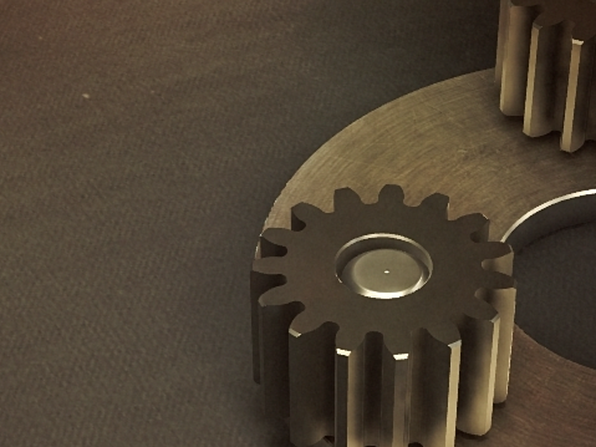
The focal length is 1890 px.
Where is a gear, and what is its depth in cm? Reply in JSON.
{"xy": [391, 364], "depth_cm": 28.7}
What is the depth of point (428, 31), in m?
0.411
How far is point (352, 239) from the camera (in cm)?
30.6
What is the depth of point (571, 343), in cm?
33.6
